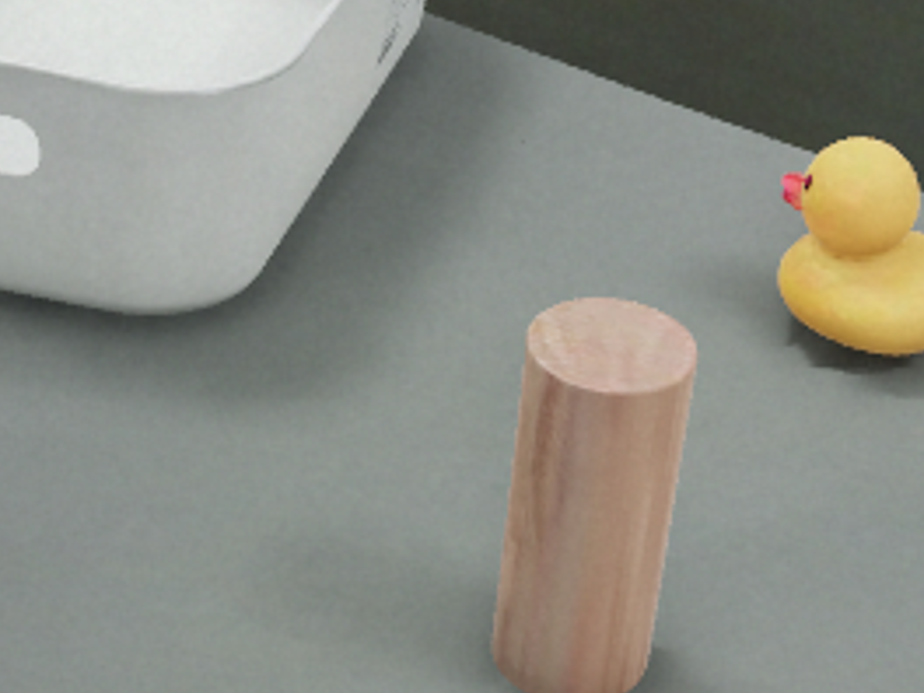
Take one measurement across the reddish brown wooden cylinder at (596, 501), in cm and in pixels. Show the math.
Actual size ≈ 4.3 cm
Opposite edges: (508, 491), (671, 510)
Size in the image = sqrt((671 - 508)^2 + (510 - 491)^2) = 164 px
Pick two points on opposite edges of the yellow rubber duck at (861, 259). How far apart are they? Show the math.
Actual size ≈ 5.3 cm
Opposite edges: (794, 312), (916, 217)
Size in the image = sqrt((916 - 794)^2 + (312 - 217)^2) = 155 px
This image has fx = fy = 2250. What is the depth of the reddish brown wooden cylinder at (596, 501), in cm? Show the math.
Distance = focal length * actual size / size in the image = 2250 * 4.3 / 164 = 59.0 cm
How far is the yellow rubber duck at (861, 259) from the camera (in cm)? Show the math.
Distance = focal length * actual size / size in the image = 2250 * 5.3 / 155 = 76.9 cm
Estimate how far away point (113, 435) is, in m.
0.678
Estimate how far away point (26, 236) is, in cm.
71.0
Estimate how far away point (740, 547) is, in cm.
68.2
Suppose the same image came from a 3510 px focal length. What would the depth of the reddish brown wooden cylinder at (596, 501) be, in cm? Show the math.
Distance = focal length * actual size / size in the image = 3510 * 4.3 / 164 = 92.0 cm
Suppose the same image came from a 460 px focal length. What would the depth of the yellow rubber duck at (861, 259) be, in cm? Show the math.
Distance = focal length * actual size / size in the image = 460 * 5.3 / 155 = 15.7 cm
